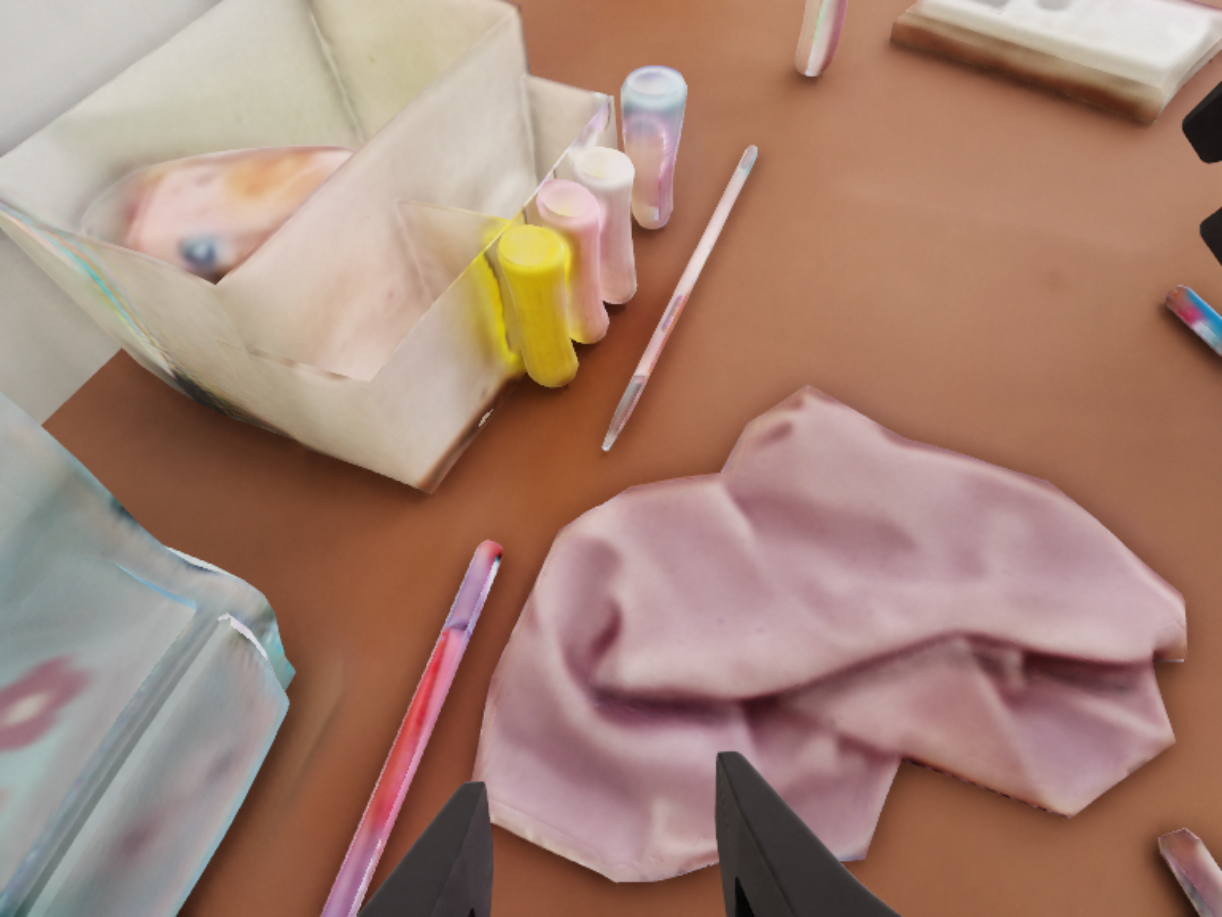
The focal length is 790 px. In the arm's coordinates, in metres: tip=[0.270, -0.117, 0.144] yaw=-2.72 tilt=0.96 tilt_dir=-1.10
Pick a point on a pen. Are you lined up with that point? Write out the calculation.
Pen: pixel (1197, 879)
Spot straight below the gripper: (648, 881)
Gap right in the picture ≈ 0.137 m
Gap up in the picture ≈ -0.007 m
Picture right, in the arm's axes = (cos(yaw), sin(yaw)) = (cos(-2.72), sin(-2.72)) = (-0.912, -0.409)
Picture up, in the arm's axes = (-sin(yaw), cos(yaw)) = (0.409, -0.912)
Move = gap right · picture right + gap up · picture up = 0.137 · (-0.912, -0.409) + (-0.007) · (0.409, -0.912) = (-0.128, -0.050) m
New position = tip + move = (0.270, -0.117) + (-0.128, -0.050) = (0.142, -0.167) m
Length of the move = √((-0.128)² + (-0.050)²) = 0.137 m
Lined up (within 0.02 m)? 0.137 ≥ 0.02, so no
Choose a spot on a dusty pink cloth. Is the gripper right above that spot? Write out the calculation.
Dusty pink cloth: pixel (790, 588)
Spot straight below the gripper: (648, 881)
Gap right in the picture ≈ 0.050 m
Gap up in the picture ≈ 0.077 m
Picture right, in the arm's axes = (cos(yaw), sin(yaw)) = (cos(-2.72), sin(-2.72)) = (-0.912, -0.409)
Picture up, in the arm's axes = (-sin(yaw), cos(yaw)) = (0.409, -0.912)
Move = gap right · picture right + gap up · picture up = 0.050 · (-0.912, -0.409) + 0.077 · (0.409, -0.912) = (-0.014, -0.091) m
New position = tip + move = (0.270, -0.117) + (-0.014, -0.091) = (0.256, -0.208) m
Length of the move = √((-0.014)² + (-0.091)²) = 0.092 m
Lined up (within 0.02 m)? 0.092 ≥ 0.02, so no
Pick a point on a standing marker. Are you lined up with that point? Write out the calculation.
Standing marker: pixel (820, 15)
Spot straight below the gripper: (648, 881)
Gap right in the picture ≈ 0.107 m
Gap up in the picture ≈ 0.350 m
Picture right, in the arm's axes = (cos(yaw), sin(yaw)) = (cos(-2.72), sin(-2.72)) = (-0.912, -0.409)
Picture up, in the arm's axes = (-sin(yaw), cos(yaw)) = (0.409, -0.912)
Move = gap right · picture right + gap up · picture up = 0.107 · (-0.912, -0.409) + 0.350 · (0.409, -0.912) = (0.046, -0.363) m
New position = tip + move = (0.270, -0.117) + (0.046, -0.363) = (0.316, -0.480) m
Length of the move = √(0.046² + (-0.363)²) = 0.366 m
Lined up (within 0.02 m)? 0.366 ≥ 0.02, so no
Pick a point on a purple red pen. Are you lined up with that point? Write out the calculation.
Purple red pen: pixel (374, 842)
Spot straight below the gripper: (648, 881)
Gap right in the picture ≈ -0.075 m
Gap up in the picture ≈ 0.014 m
Picture right, in the arm's axes = (cos(yaw), sin(yaw)) = (cos(-2.72), sin(-2.72)) = (-0.912, -0.409)
Picture up, in the arm's axes = (-sin(yaw), cos(yaw)) = (0.409, -0.912)
Move = gap right · picture right + gap up · picture up = -0.075 · (-0.912, -0.409) + 0.014 · (0.409, -0.912) = (0.074, 0.018) m
New position = tip + move = (0.270, -0.117) + (0.074, 0.018) = (0.344, -0.099) m
Length of the move = √(0.074² + 0.018²) = 0.076 m
Lined up (within 0.02 m)? 0.076 ≥ 0.02, so no
